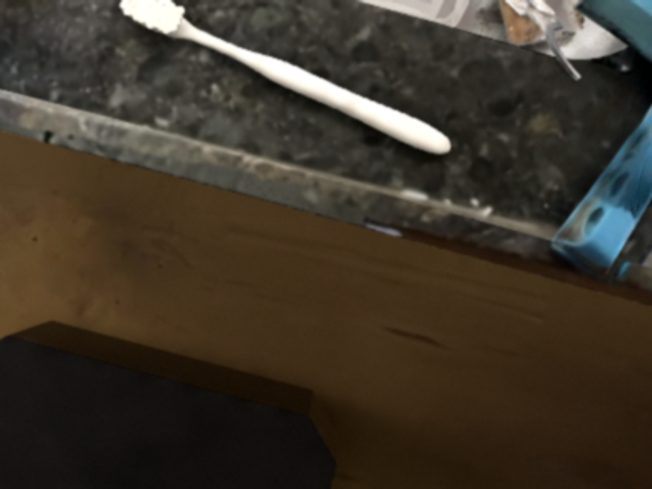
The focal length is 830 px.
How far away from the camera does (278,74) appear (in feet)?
1.451

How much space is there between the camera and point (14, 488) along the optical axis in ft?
4.249

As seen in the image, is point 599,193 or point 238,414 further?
point 238,414

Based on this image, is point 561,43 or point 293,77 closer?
point 293,77

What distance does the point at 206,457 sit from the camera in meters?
1.292

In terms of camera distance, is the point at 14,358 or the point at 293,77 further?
the point at 14,358

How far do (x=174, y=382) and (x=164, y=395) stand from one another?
0.082ft

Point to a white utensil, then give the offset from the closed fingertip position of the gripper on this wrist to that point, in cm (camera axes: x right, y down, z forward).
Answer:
(361, 107), offset (1.7, -10.0, 33.2)

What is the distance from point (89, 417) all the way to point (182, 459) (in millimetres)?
157

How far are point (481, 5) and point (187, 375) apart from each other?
3.036 feet

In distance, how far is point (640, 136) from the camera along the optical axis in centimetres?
42.1

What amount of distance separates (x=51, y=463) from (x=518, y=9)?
109.0 cm

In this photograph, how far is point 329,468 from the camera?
129.1 cm

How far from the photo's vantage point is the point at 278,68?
1.451 feet

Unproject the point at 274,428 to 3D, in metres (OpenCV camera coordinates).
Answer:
(-0.080, 0.285, 1.290)

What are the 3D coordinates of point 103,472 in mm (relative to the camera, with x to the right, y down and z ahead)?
(-344, 352, 1294)

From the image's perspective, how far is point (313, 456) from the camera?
1291mm

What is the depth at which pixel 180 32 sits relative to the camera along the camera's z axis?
44.7 centimetres
